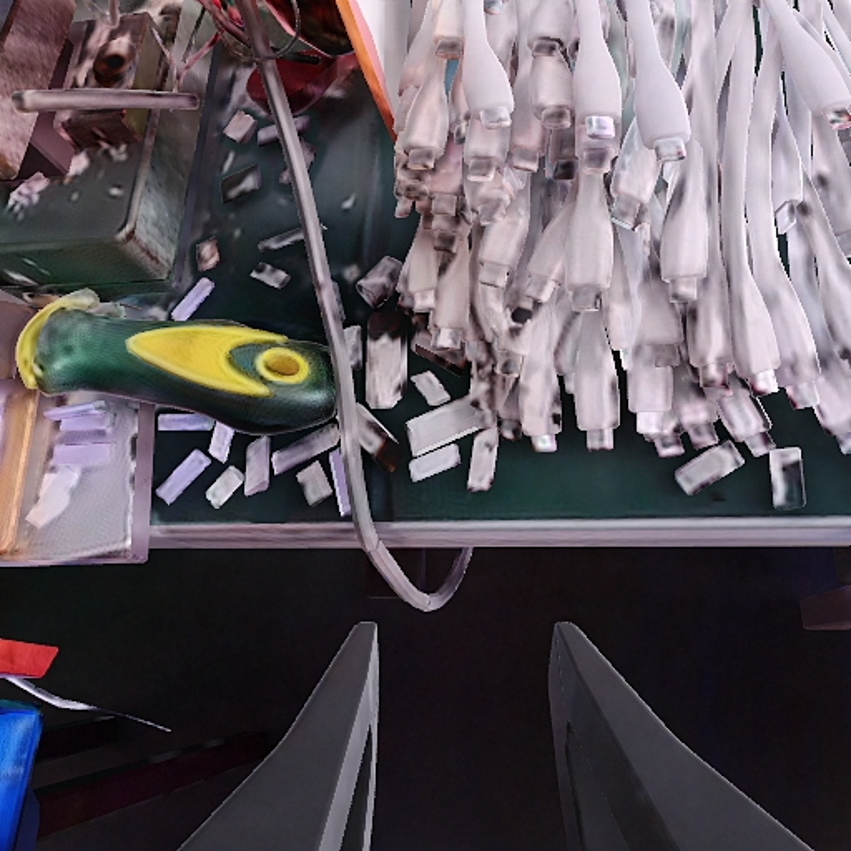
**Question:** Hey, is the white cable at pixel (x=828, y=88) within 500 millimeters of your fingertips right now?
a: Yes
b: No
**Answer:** a

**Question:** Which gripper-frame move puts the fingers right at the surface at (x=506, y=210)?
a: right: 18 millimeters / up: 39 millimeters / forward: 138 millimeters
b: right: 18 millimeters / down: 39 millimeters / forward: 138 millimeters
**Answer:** a

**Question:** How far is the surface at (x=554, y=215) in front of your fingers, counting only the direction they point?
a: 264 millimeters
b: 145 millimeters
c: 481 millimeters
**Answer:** b

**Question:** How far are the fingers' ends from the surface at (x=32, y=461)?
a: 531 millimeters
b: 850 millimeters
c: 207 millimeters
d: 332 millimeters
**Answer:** c

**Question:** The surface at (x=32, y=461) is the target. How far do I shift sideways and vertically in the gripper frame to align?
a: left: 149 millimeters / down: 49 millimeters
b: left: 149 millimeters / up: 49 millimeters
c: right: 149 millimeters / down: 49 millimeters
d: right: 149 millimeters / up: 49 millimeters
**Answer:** a

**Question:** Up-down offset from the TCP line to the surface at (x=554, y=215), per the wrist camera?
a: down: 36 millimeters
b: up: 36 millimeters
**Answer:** b

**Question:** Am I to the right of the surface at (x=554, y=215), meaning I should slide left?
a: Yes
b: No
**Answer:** b

